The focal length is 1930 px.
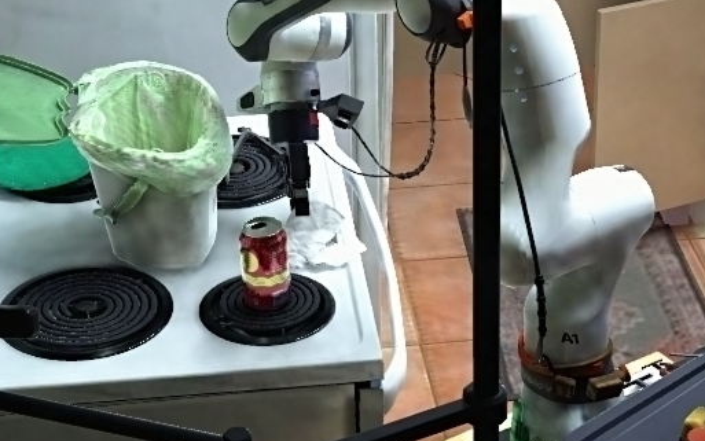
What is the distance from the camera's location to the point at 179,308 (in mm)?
2713

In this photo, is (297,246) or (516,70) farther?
(297,246)

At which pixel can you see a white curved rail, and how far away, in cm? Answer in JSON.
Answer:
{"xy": [377, 405], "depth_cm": 262.1}

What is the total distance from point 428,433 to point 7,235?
3.247 feet

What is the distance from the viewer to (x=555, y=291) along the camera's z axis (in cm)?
249.3

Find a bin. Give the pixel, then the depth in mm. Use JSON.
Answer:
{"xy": [150, 213], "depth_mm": 2727}

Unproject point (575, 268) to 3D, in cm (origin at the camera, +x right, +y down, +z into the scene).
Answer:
(28.1, 6.1, 243.7)

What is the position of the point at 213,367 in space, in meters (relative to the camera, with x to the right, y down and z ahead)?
(-0.185, 0.196, 2.574)

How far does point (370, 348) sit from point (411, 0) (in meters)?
0.50

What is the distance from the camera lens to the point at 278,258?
263.9cm

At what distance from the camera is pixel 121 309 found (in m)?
2.70

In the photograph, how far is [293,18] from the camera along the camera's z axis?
263.8cm

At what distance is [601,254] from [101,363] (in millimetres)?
688

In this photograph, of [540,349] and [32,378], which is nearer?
[540,349]

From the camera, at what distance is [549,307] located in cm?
248.4

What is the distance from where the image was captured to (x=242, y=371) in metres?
2.57

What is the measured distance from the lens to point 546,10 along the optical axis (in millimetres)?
2361

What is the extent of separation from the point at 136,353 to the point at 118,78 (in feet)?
1.57

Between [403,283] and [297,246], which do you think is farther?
[403,283]

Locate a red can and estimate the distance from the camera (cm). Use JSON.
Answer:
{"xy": [256, 234], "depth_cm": 263.4}
